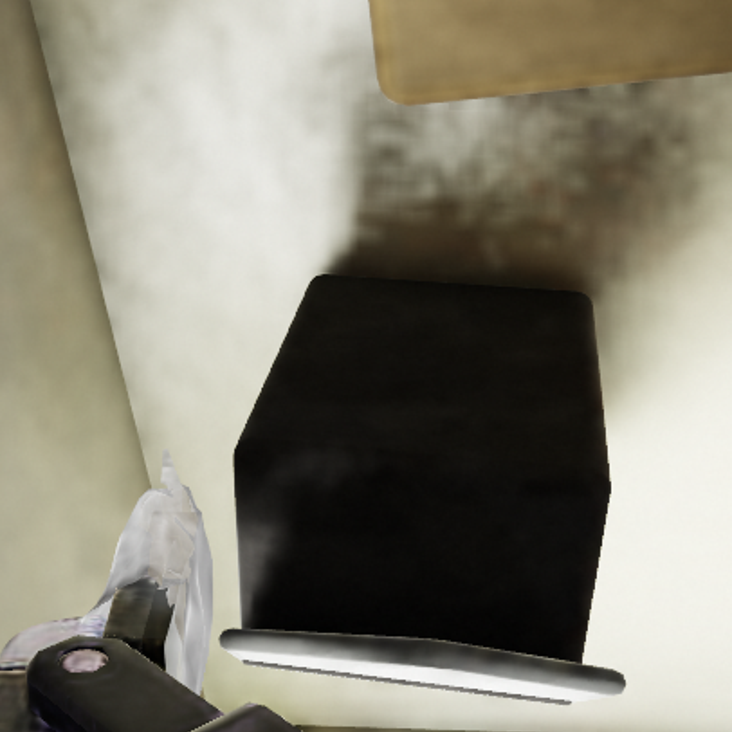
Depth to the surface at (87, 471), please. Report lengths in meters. 0.239 m
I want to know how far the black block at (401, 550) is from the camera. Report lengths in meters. 0.181 m
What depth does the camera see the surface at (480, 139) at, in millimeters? 226 mm
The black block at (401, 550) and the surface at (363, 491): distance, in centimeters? 1.3 cm
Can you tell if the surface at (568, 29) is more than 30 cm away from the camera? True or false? false
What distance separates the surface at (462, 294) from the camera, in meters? 0.232 m
